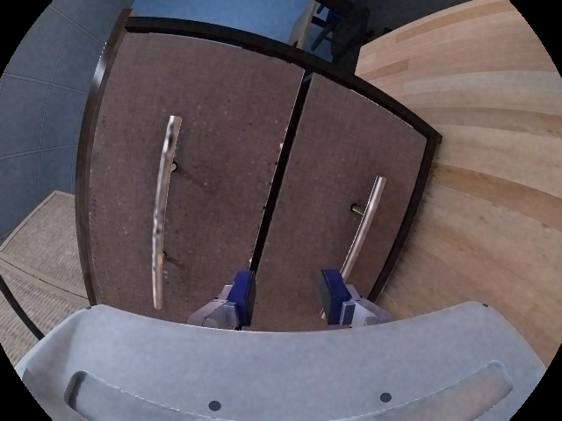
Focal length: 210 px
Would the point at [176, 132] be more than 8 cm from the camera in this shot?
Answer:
Yes.
